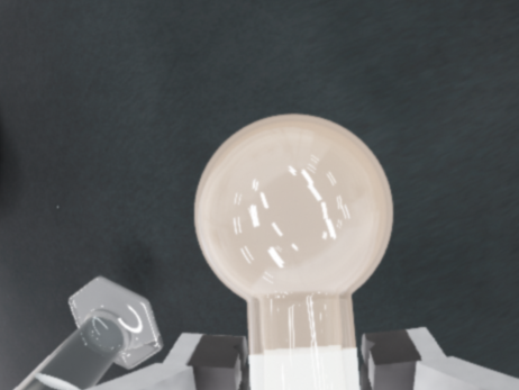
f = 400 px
Would the gripper still be short of the graduated cylinder after advancing 0.03 m in the direction it points?
yes
how much do we shift the wrist sideways to center the fingers on the graduated cylinder
Report lengths in m. Reply in plain English.
Measured sideways from the fingers, the position of the graduated cylinder is 0.103 m to the left.
Wrist camera view: which way, up or down, to aim the gripper at the graduated cylinder? Reply in plain English.
In image space, the end effector points at the graduated cylinder after moving down.
